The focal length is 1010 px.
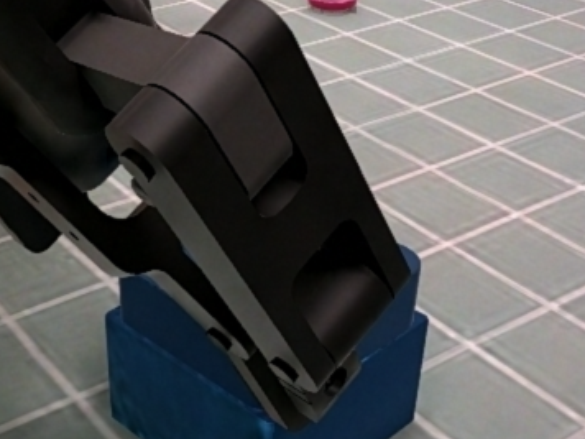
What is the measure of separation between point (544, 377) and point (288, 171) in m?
0.202

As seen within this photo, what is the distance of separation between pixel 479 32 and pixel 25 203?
389 millimetres

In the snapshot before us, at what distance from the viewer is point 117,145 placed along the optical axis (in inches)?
4.98

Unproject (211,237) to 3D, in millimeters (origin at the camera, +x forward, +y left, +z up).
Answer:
(130, 10, -2)

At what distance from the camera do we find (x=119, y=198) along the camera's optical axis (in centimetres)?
40.4

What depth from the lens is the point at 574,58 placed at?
1.819 feet

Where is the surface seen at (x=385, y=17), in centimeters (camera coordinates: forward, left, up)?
(60.2, -5.3, 11.6)

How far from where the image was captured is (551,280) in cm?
36.6

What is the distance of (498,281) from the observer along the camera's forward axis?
0.363 m

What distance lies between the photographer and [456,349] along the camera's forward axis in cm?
32.8

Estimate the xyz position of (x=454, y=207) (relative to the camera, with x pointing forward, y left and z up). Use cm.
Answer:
(40.8, -6.4, 0.4)

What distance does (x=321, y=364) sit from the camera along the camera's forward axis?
6.02 inches

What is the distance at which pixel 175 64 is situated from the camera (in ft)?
0.409

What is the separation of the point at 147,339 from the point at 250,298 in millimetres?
128

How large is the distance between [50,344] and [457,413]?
0.129 m

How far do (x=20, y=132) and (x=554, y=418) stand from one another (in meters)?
0.198

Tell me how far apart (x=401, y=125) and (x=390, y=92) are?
3.8 cm

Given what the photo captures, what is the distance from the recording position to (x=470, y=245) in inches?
15.12
